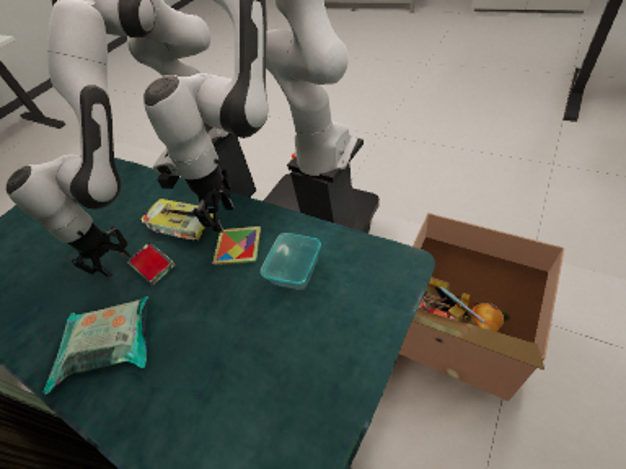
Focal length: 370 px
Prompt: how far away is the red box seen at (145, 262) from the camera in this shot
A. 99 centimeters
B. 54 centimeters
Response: A. 99 centimeters

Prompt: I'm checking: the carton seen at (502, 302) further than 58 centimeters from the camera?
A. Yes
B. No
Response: A. Yes

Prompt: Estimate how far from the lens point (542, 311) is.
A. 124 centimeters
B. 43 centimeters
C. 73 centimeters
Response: A. 124 centimeters

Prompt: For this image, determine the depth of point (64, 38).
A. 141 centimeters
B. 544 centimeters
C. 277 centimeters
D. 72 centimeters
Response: D. 72 centimeters

